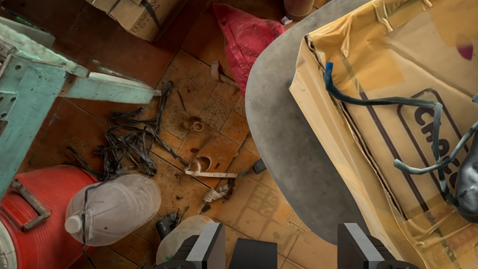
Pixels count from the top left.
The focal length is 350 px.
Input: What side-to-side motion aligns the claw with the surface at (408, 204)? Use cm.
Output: right 8.6
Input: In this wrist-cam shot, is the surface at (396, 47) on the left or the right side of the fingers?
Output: right
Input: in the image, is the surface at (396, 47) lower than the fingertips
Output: no
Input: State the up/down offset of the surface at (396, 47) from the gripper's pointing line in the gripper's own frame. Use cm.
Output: up 9.6
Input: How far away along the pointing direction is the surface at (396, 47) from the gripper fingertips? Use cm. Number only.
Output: 10.0
